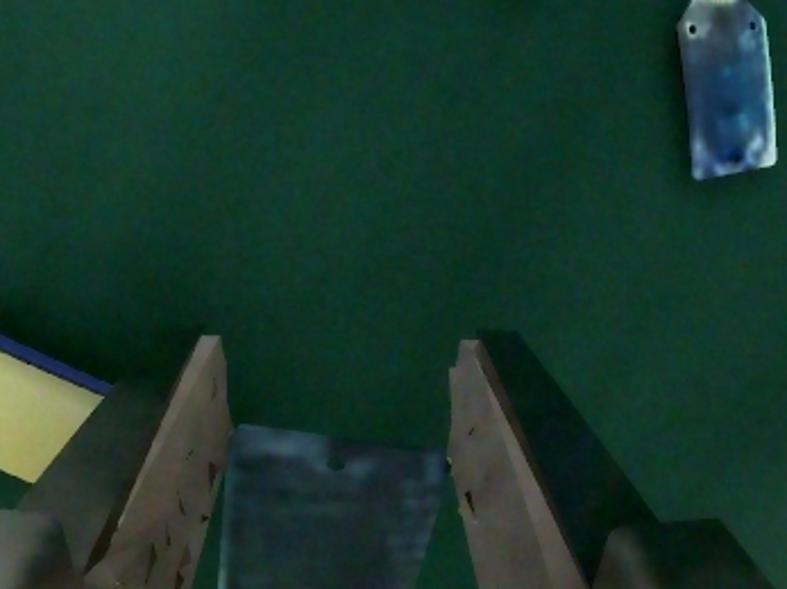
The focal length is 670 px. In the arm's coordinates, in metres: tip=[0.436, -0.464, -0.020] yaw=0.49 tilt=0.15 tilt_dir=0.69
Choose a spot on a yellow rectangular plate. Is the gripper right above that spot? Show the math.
Yellow rectangular plate: at (26, 433)
Spot straight below the gripper: (302, 274)
Error right in the image ≈ -0.047 m
Error up in the image ≈ -0.018 m
Image right, in the arm's axes = (cos(yaw), sin(yaw)) = (cos(0.49), sin(0.49)) = (0.882, 0.471)
Image up, in the arm's axes = (-sin(yaw), cos(yaw)) = (-0.471, 0.882)
Move = error right · image right + error up · image up = -0.047 · (0.882, 0.471) + (-0.018) · (-0.471, 0.882) = (-0.033, -0.038) m
Target = tip + move = (0.436, -0.464) + (-0.033, -0.038) = (0.403, -0.502) m
Distance to move = √((-0.033)² + (-0.038)²) = 0.050 m
Lined up (within 0.02 m)? 0.050 ≥ 0.02, so no
